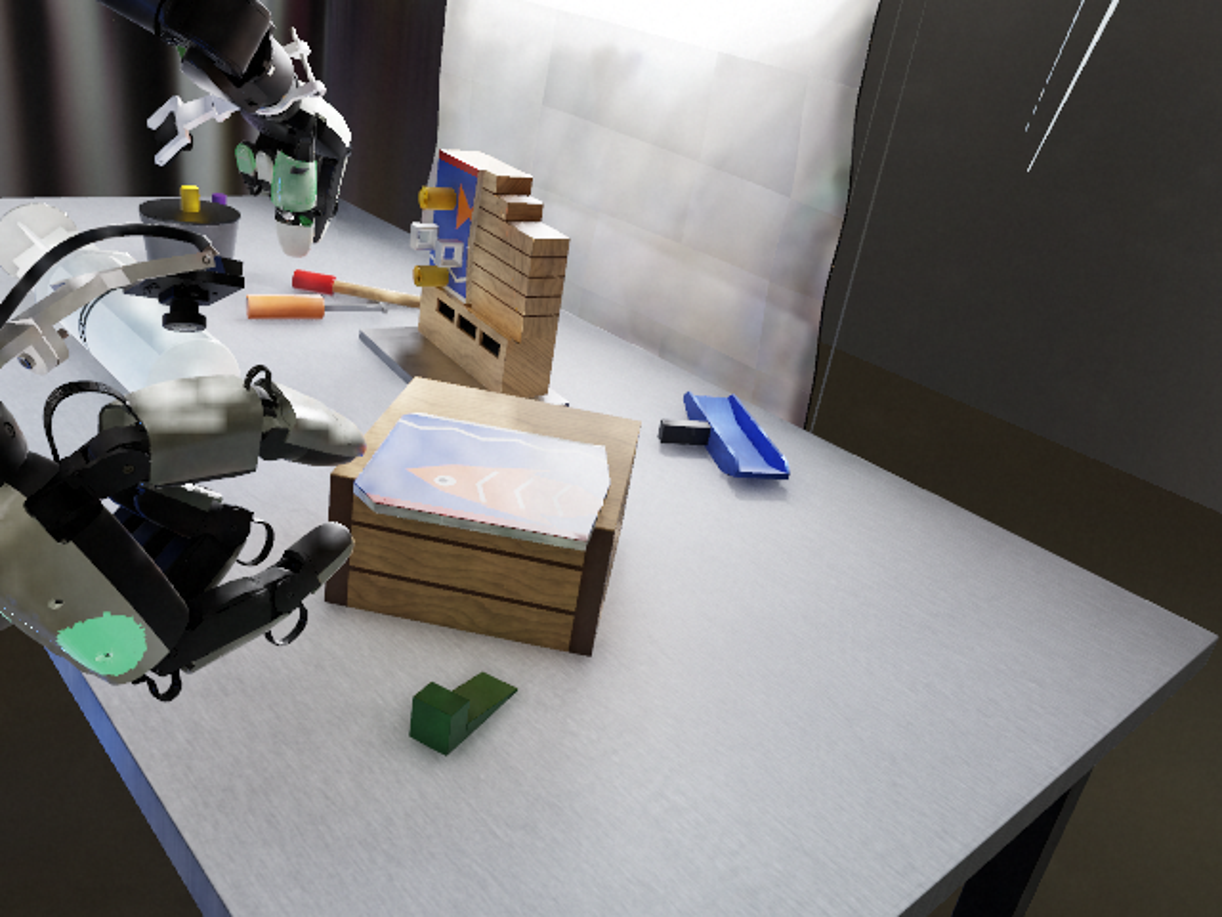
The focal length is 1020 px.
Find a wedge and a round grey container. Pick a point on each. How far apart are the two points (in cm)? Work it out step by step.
Wedge: pixel (443, 713), depth ≈ 45.7 cm
Round grey container: pixel (159, 211), depth ≈ 99.4 cm
Offset across the image ≈ 51.2 cm
Depth offset = 99.4 − 45.7 = 53.7 cm
Straight-line distance = √(offset across the image² + depth offset²) = √(51.2² + 53.7²) = 74.2 cm
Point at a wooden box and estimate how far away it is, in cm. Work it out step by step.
Location: (413, 465)
Edges: (372, 458), (605, 500)
Size in pixels = √((605 − 372)² + (500 − 458)²) = 237 px
Actual size ≈ 12.4 cm
Depth = focal length × actual size / size in pixels = 1020 × 12.4 / 237 = 53.4 cm
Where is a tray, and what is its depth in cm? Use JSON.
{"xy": [736, 449], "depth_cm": 82.7}
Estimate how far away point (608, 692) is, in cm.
52.7
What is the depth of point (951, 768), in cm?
51.6
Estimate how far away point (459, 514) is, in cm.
49.4
